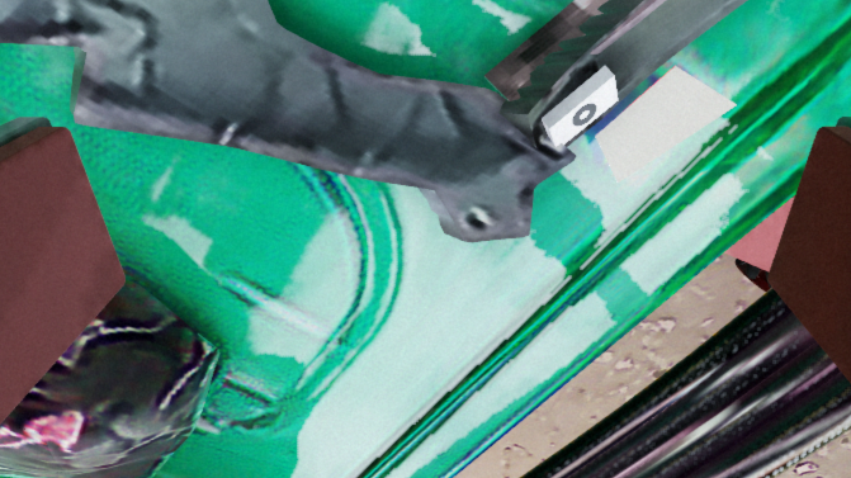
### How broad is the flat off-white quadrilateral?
approximately 19 mm

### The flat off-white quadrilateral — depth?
approximately 159 mm

